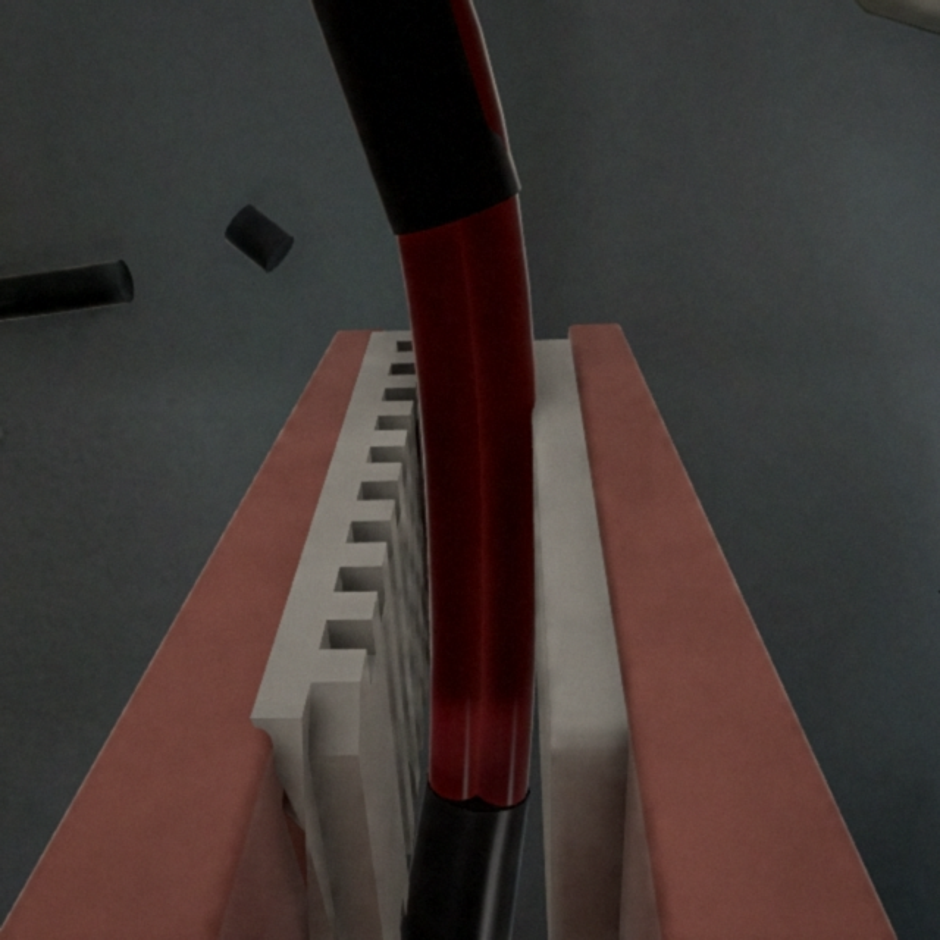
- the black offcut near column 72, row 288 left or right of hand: Left
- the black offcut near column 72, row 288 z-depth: 10.1 centimeters
